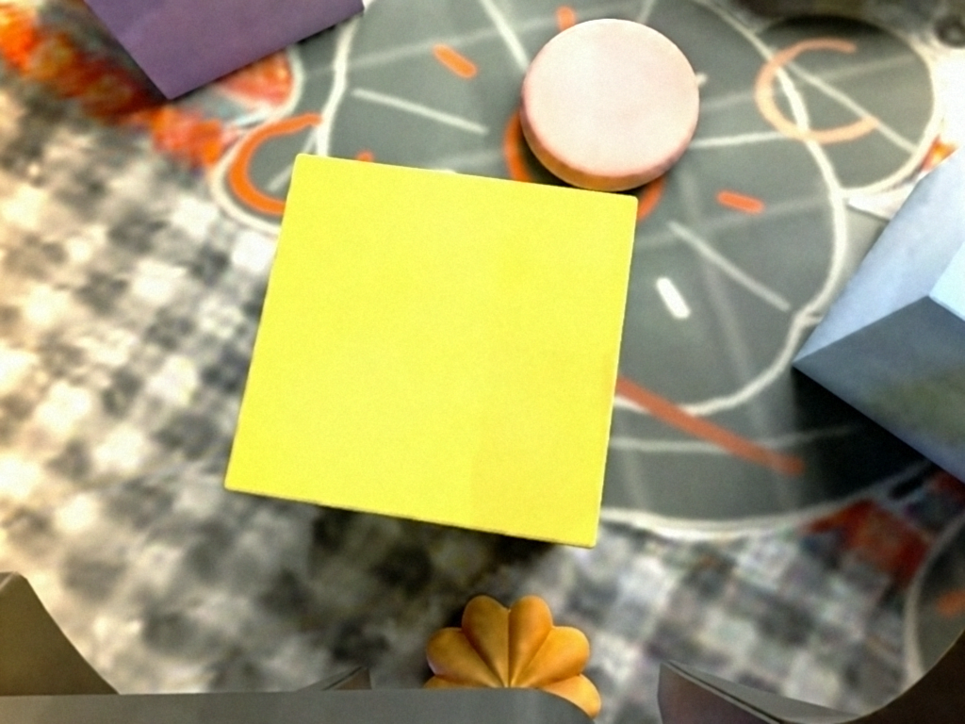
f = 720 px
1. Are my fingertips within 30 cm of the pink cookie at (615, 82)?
Yes.
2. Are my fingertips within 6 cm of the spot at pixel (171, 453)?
No.
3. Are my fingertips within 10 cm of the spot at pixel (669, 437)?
Yes.
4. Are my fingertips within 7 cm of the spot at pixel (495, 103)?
No.
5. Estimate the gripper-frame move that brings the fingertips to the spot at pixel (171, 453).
8.4 cm left, then 2.9 cm up, then 4.1 cm forward.
